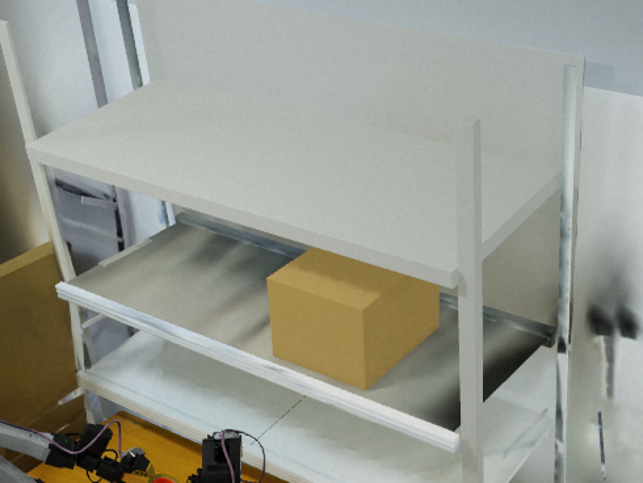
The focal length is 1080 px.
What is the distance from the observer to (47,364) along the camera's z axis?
11.015 ft

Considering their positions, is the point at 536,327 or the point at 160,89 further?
the point at 160,89

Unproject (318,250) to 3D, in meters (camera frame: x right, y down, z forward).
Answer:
(-0.009, 0.023, 2.878)

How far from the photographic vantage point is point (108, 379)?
134.34 inches

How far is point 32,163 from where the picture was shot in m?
3.106

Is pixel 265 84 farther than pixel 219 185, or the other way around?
pixel 265 84

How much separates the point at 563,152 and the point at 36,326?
1.679 meters

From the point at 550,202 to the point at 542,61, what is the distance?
0.377 meters

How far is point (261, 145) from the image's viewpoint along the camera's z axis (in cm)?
291.0

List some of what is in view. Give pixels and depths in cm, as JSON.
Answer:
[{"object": "brown rectangular slab", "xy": [0, 326], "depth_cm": 315.4}, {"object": "white shelving rack", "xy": [213, 142], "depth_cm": 295.0}]

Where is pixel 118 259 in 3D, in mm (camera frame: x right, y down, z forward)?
(-635, 56, 3393)

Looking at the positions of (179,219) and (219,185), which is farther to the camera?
(179,219)

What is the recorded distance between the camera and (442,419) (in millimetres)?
2588

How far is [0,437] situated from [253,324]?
2.390 feet

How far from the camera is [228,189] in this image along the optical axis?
2.701 metres

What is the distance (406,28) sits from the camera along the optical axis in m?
2.745

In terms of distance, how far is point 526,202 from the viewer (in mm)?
2519

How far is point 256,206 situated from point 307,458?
80.7 cm
